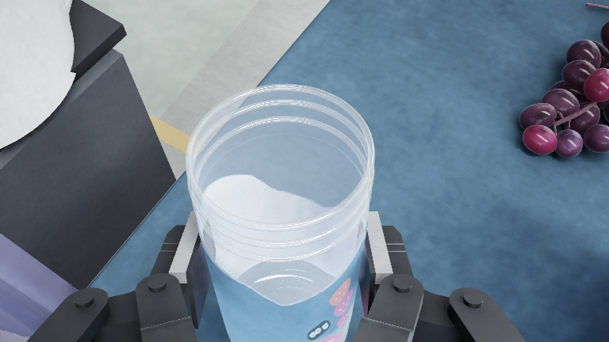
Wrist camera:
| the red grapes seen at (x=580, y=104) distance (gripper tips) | 248 mm |
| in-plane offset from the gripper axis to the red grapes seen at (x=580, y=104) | right by 184 mm, down by 11 mm |
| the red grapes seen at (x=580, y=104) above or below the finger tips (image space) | above |
